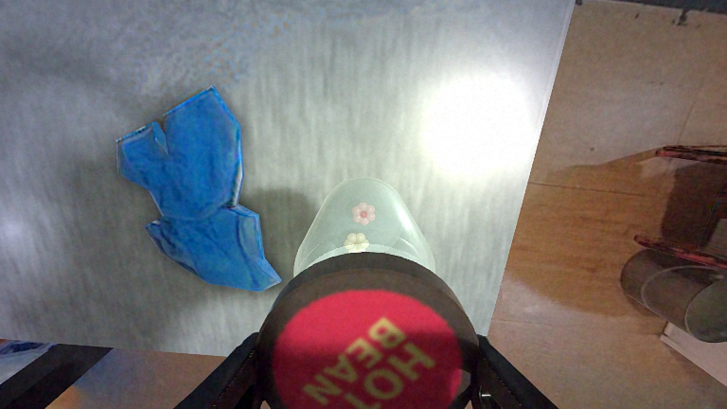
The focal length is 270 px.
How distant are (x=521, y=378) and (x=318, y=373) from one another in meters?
0.057

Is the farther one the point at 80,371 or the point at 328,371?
the point at 80,371

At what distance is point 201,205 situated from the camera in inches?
8.44

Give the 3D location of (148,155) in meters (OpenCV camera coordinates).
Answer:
(-0.161, -0.036, 0.204)

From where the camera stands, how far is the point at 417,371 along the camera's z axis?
0.085 metres

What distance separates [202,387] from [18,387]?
1.801 ft

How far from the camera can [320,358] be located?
8.4 cm

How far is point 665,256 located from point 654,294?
156 mm

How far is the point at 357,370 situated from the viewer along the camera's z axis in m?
0.085

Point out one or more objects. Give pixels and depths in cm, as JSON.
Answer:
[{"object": "blue cloth", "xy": [203, 197], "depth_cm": 21.3}]

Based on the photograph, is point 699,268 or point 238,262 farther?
point 699,268

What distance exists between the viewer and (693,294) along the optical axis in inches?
34.58

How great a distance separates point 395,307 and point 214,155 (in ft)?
0.611

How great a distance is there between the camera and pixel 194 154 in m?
0.204

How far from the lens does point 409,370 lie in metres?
0.085

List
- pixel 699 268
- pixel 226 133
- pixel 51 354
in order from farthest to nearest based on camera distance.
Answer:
pixel 699 268
pixel 51 354
pixel 226 133

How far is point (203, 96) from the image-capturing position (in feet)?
0.646

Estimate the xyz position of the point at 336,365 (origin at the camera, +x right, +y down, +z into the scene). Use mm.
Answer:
(-8, 50, 84)
